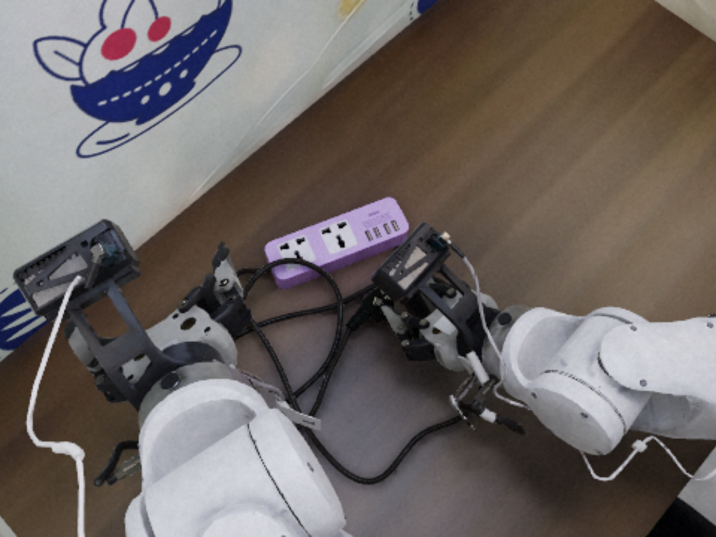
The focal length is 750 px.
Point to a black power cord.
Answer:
[257,273]

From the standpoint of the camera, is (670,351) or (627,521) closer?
(670,351)

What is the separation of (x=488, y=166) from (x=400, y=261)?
1.058 feet

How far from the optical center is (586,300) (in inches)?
33.48

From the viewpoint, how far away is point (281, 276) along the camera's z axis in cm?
81.6

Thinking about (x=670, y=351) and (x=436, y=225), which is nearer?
(x=670, y=351)

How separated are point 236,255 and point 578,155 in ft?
1.414

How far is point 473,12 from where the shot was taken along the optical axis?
3.304ft

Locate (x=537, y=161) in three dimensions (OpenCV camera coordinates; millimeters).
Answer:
(219, -130, 920)

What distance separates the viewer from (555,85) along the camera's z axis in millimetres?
965

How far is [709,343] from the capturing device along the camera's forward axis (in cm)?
56.4

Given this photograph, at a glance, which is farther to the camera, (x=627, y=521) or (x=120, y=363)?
(x=627, y=521)

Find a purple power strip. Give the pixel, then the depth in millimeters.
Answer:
[324,246], 832 millimeters

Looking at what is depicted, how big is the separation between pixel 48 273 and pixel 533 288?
555 mm

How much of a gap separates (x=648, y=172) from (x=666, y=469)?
1.161ft

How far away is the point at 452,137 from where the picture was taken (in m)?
0.929

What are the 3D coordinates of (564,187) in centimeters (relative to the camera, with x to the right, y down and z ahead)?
(24.8, -9.8, 90.7)

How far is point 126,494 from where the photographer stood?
29.69 inches

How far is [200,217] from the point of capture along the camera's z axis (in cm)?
87.7
